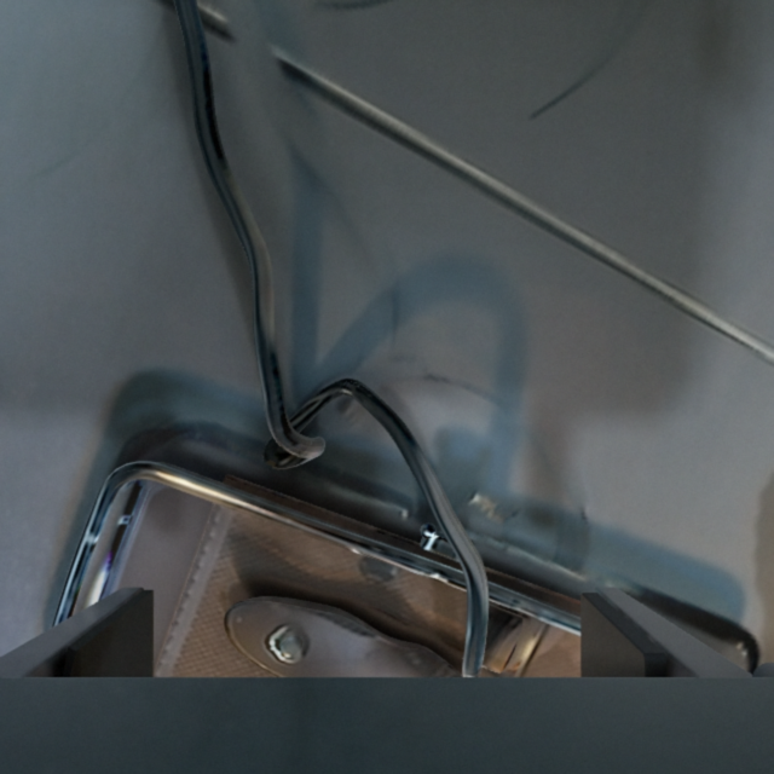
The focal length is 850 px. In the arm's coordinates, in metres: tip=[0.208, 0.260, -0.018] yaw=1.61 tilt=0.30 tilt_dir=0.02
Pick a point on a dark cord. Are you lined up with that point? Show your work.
Dark cord: at (289, 446)
Where the gripper would land: (373, 544)
Gap right in the image ≈ -0.018 m
Gap up in the image ≈ 0.030 m
Image right, in the arm's axes = (cos(yaw), sin(yaw)) = (cos(1.61), sin(1.61)) = (-0.039, 0.999)
Image up, in the arm's axes = (-sin(yaw), cos(yaw)) = (-0.999, -0.039)
Move = gap right * image right + gap up * image up = -0.018 * (-0.039, 0.999) + 0.030 * (-0.999, -0.039) = (-0.029, -0.019) m
Target = tip + move = (0.208, 0.260) + (-0.029, -0.019) = (0.179, 0.241) m
Distance to move = sqrt((-0.029)^2 + (-0.019)^2) = 0.035 m
Lined up (within 0.02 m)? 0.035 >= 0.02, so no
